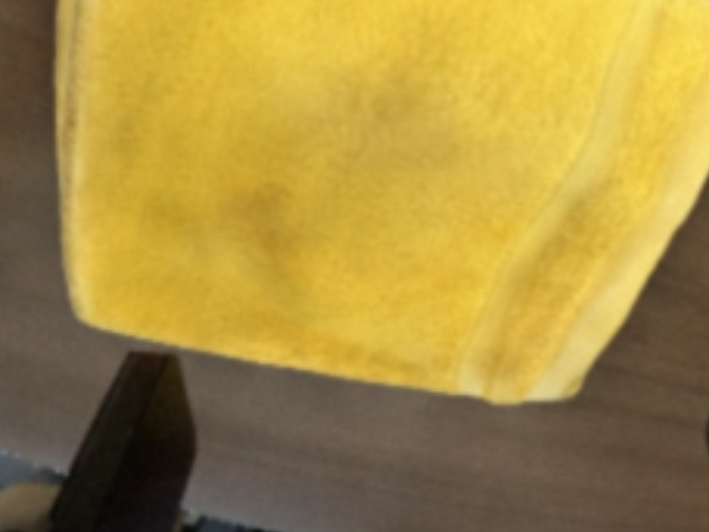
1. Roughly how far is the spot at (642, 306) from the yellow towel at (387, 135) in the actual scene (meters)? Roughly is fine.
about 0.12m
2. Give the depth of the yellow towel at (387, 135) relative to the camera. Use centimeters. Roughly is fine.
about 17cm
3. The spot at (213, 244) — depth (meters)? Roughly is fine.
about 0.19m
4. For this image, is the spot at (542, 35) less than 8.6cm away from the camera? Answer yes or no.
no
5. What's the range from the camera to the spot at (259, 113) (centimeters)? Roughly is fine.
about 17cm
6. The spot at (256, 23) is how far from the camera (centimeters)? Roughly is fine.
about 14cm
